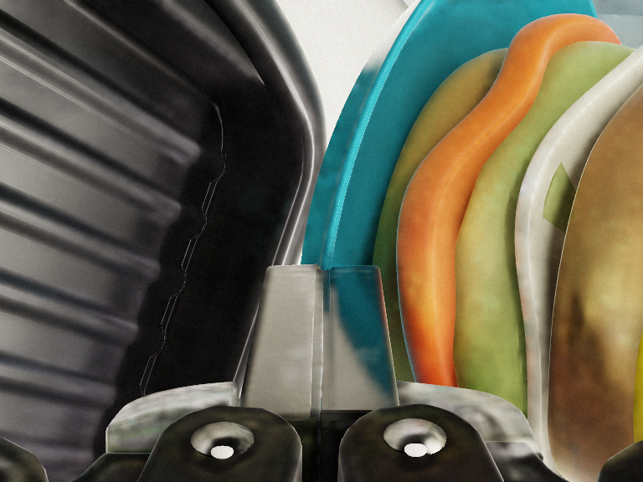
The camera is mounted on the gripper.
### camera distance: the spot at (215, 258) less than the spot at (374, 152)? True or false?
false

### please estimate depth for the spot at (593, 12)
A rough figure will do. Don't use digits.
sixteen centimetres

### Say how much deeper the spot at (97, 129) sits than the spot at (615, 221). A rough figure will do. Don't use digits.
eleven centimetres

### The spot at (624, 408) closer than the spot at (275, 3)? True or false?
true

